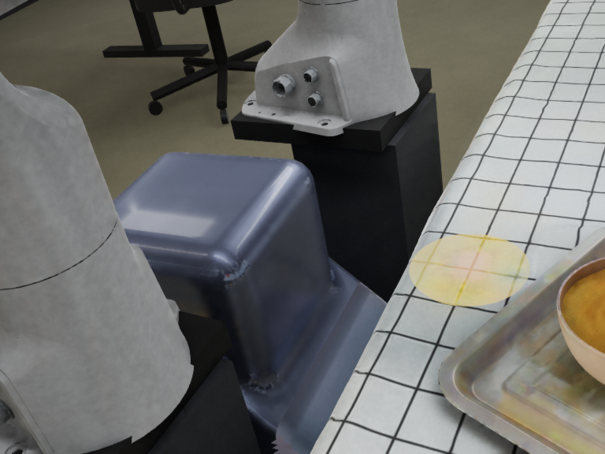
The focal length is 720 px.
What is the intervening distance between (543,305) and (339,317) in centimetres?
32.5

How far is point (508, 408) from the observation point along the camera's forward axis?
49.1 cm

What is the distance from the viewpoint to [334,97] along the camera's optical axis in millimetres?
833

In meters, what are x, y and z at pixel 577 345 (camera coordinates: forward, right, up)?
(0.463, 0.174, -0.075)

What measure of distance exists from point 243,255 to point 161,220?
106mm

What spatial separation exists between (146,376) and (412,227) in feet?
1.632

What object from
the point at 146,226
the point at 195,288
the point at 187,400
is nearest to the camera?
the point at 187,400

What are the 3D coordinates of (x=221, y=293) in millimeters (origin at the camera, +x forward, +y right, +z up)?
(665, -75, -62)

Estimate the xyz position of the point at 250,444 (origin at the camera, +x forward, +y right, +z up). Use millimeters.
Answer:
(626, -46, -189)

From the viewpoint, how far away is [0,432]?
0.517 metres

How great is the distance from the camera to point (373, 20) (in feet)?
2.608

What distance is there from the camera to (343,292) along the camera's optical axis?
34.30 inches

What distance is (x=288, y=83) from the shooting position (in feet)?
2.786

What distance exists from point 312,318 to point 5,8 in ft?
1.649

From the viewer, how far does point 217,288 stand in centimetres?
66.2

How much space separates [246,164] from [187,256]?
0.524ft

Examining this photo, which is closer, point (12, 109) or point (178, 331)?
point (12, 109)

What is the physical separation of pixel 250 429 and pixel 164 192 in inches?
10.90

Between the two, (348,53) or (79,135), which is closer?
(79,135)

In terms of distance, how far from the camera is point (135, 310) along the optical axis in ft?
1.604

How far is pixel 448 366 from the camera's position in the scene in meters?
0.513

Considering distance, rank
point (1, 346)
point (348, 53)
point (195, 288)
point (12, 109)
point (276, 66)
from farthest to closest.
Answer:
point (276, 66)
point (348, 53)
point (195, 288)
point (1, 346)
point (12, 109)
